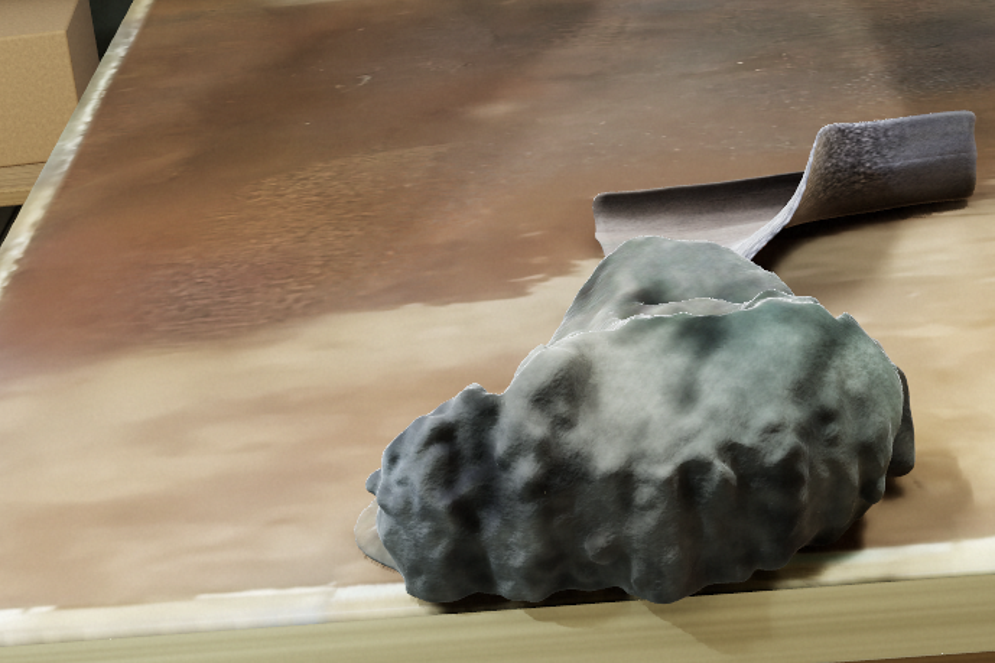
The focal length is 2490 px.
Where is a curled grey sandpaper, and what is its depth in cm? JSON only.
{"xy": [920, 152], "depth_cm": 80.5}
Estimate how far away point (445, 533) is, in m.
0.590
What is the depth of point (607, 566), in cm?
59.7
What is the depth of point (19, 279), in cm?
85.2
